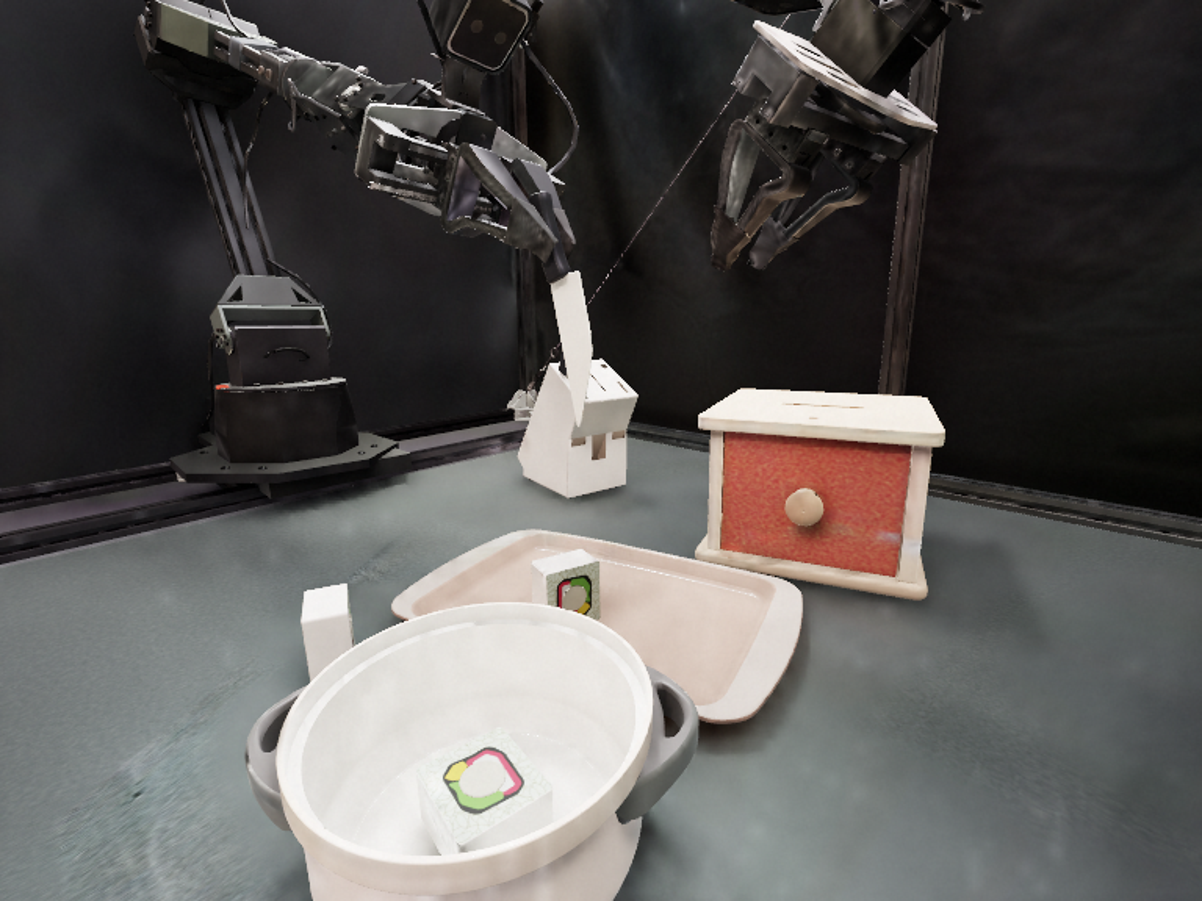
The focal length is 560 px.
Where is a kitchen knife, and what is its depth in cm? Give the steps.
Position in the image: (567, 305)
Edge pixels: (543, 190), (586, 388)
Size in pixels = √((586 − 543)² + (388 − 190)²) = 203 px
Physical size ≈ 12.0 cm
Distance = focal length × physical size / size in pixels = 560 × 12.0 / 203 = 33.1 cm
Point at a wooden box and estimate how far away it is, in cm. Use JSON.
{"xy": [852, 493], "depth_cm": 36.6}
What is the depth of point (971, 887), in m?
0.183
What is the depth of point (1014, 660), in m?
0.299
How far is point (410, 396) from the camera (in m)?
0.864
